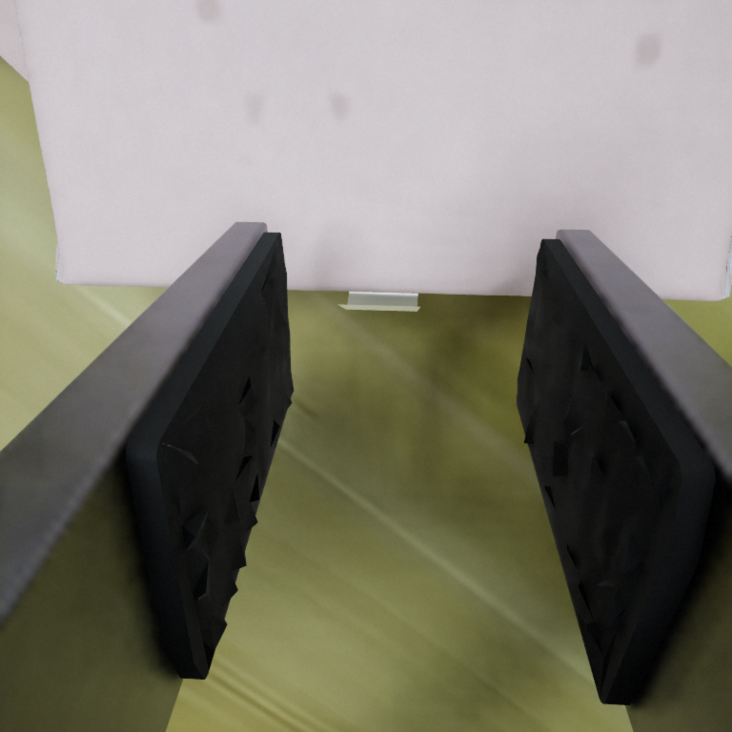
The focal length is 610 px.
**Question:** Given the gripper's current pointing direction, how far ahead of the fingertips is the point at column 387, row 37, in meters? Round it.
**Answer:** The point at column 387, row 37: 0.04 m.

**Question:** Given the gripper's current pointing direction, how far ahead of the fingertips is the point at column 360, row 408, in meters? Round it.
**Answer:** The point at column 360, row 408: 0.09 m.

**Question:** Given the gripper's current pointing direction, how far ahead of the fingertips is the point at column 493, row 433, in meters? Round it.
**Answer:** The point at column 493, row 433: 0.08 m.

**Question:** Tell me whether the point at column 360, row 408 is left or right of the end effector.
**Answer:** That's left.

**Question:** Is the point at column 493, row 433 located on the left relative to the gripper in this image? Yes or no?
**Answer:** no

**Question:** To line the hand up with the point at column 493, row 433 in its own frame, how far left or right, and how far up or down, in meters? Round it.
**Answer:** You'd move 0.03 m right and 0.08 m down.

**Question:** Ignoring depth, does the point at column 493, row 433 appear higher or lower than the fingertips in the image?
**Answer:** In the image, the point at column 493, row 433 appears lower than the fingertips.

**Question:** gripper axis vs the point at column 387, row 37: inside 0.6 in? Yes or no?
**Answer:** no

